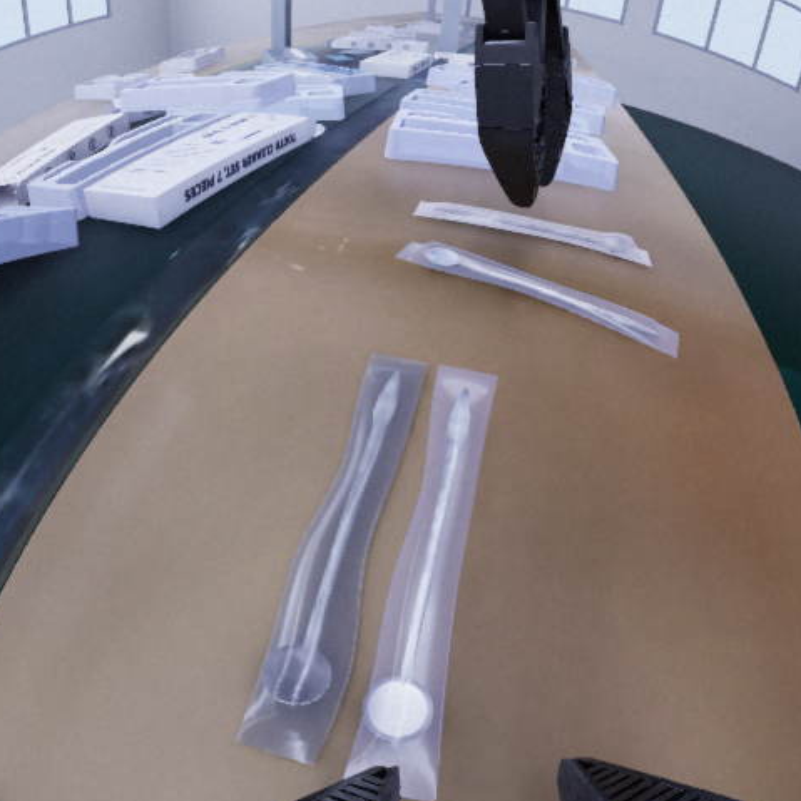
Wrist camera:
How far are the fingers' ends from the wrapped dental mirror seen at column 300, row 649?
2.9 in
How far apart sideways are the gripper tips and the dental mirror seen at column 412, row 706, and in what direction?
left: 0.6 in
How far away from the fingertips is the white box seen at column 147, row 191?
16.7 in
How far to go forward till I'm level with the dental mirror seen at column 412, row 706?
1.8 in
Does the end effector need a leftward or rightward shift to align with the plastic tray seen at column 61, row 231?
left
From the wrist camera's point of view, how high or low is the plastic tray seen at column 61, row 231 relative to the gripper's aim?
up: 9.1 in
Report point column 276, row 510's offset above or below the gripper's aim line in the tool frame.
up: 1.8 in
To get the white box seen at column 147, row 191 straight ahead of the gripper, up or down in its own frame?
up
